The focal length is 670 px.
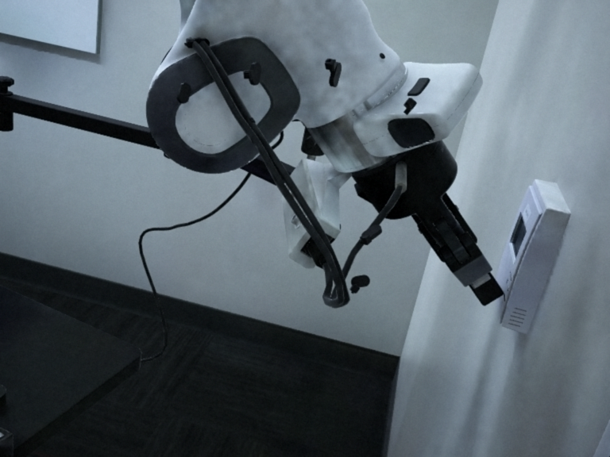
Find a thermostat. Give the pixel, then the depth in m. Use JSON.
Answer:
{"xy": [527, 256], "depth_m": 0.551}

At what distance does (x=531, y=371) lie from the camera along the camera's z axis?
1.743 ft

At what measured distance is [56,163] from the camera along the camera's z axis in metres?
2.152

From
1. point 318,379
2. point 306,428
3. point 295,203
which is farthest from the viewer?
point 318,379

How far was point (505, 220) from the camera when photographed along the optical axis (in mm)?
822

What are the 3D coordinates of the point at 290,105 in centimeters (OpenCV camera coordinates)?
(-1.0, -8.5, 46.0)

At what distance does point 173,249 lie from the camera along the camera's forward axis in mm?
2181

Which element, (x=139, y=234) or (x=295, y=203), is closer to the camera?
(x=295, y=203)

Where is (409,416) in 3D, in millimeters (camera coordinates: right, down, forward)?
(221, 399, 1408)

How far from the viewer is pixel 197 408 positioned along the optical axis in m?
1.917

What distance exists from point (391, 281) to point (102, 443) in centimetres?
94.8

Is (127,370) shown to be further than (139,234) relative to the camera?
No

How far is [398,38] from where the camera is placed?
70.79 inches

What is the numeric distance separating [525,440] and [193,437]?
1445 mm

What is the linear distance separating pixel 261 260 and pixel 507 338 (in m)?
1.517

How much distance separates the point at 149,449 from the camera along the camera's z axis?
1739 mm

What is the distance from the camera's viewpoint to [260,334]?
222.9 cm

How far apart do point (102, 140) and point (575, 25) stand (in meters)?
1.676
